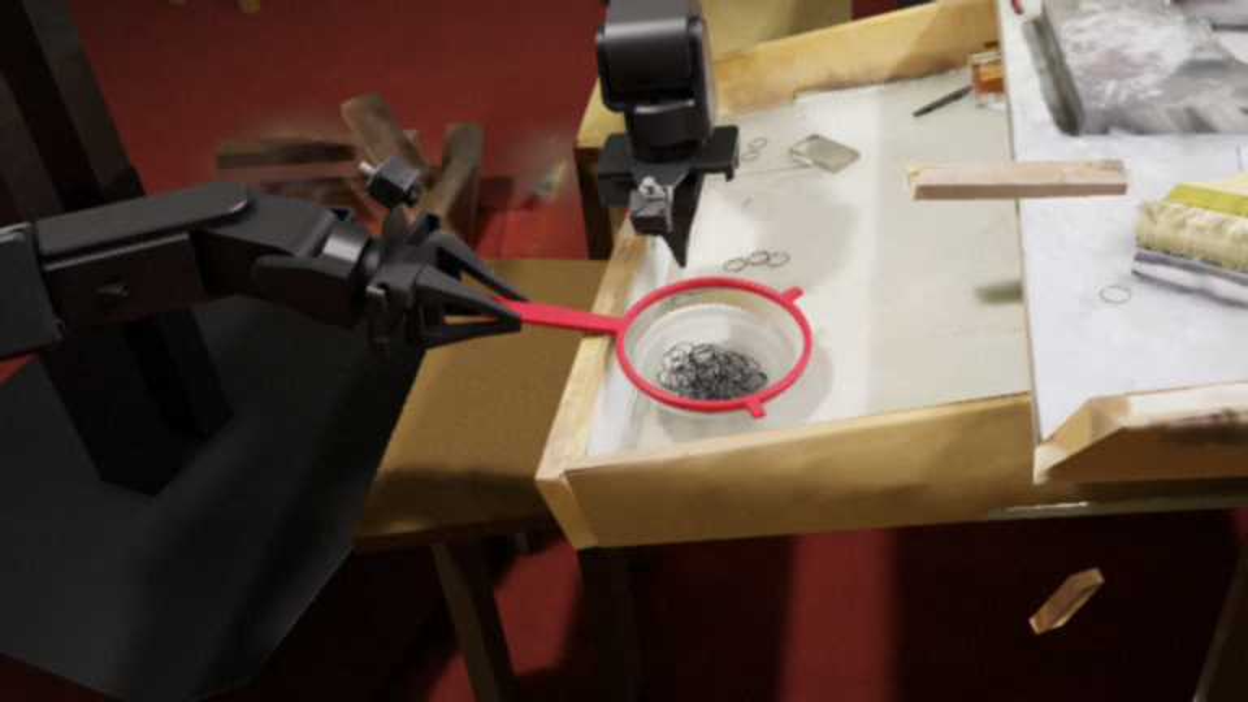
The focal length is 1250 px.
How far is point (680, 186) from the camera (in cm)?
91.8
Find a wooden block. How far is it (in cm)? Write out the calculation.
Location: (983, 176)
Endpoints: (903, 182), (1127, 177)
Span in the image = √((1127 - 903)² + (182 - 177)²) = 224 px
Actual span ≈ 14.1 cm
Distance from the camera = focal length × actual span / span in the image = 1250 × 14.1 / 224 = 78.7 cm
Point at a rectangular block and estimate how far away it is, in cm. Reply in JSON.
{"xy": [839, 155], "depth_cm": 112.9}
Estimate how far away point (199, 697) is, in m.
1.20
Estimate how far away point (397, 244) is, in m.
0.91
